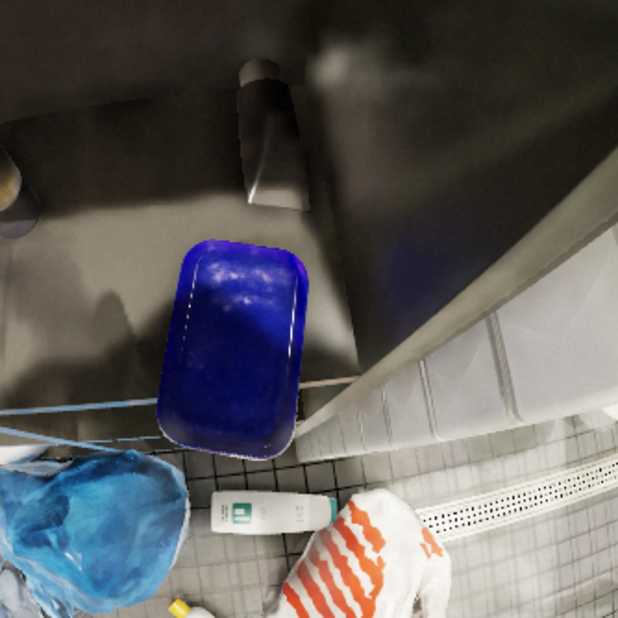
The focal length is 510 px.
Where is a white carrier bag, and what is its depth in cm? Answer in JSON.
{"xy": [332, 613], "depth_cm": 61.8}
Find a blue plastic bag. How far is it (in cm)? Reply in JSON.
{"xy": [111, 517], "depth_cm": 61.8}
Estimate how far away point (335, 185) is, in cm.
26.8
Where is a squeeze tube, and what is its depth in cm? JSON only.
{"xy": [265, 98], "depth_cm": 27.8}
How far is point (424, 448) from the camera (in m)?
0.858
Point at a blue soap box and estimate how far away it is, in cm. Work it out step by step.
Position in the image: (219, 315)
Edge pixels: (220, 453), (252, 244)
Span in the image = sqrt((252 - 220)^2 + (453 - 244)^2) = 211 px
Actual span ≈ 10.0 cm
Depth = focal length * actual span / span in the image = 510 * 10.0 / 211 = 24.2 cm
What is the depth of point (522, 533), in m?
0.813
